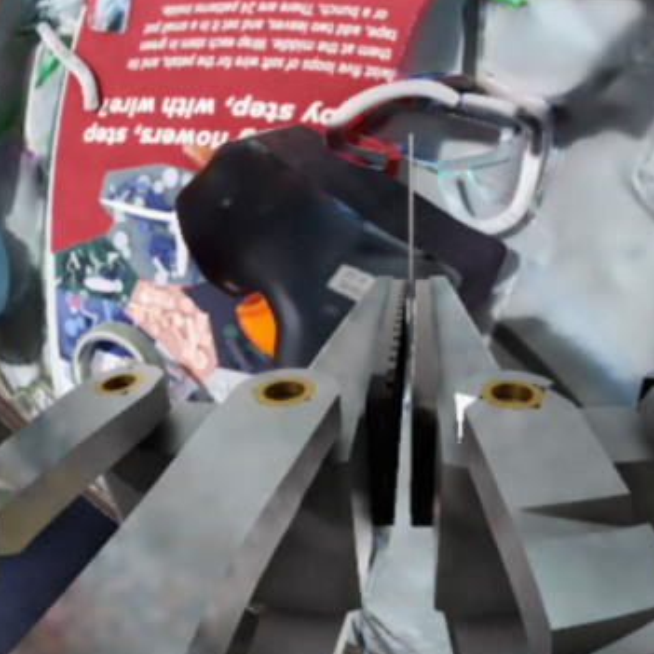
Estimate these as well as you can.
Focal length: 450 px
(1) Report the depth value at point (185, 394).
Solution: 7.9 in
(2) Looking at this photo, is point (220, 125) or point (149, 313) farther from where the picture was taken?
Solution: point (149, 313)
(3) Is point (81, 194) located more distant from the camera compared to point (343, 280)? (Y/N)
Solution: Y
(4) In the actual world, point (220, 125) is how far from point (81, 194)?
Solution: 3.0 in
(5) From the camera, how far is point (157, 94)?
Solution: 6.4 in
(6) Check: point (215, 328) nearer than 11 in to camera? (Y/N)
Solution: Y
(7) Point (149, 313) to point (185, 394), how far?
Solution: 1.5 in
